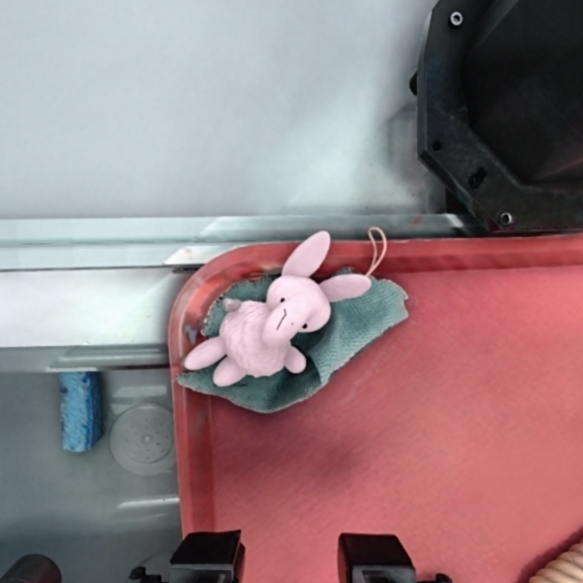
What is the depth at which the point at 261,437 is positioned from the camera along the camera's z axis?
19.6 centimetres

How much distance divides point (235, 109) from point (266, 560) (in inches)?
12.06

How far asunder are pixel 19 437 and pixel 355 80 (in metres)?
0.378

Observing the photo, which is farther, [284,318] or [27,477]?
[27,477]

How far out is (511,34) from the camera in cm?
14.0

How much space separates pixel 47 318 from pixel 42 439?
5.17 inches

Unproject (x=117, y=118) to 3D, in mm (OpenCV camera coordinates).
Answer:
(-114, -112, 210)

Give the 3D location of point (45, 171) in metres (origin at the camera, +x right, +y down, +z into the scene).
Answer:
(-0.161, -0.077, 0.207)

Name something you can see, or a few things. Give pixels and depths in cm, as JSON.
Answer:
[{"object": "pink bunny", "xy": [251, 343], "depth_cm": 15.7}, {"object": "blue sponge", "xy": [88, 406], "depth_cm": 23.1}]

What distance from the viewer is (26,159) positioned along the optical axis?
0.206m

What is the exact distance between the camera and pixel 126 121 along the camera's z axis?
211 millimetres

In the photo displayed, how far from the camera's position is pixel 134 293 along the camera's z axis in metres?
0.195

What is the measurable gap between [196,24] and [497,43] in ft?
0.596

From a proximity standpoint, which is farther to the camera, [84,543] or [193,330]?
[84,543]

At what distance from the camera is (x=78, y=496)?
0.820ft

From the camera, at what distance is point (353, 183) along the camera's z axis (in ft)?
0.734

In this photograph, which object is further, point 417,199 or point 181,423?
point 417,199

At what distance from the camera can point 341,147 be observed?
22.3 centimetres
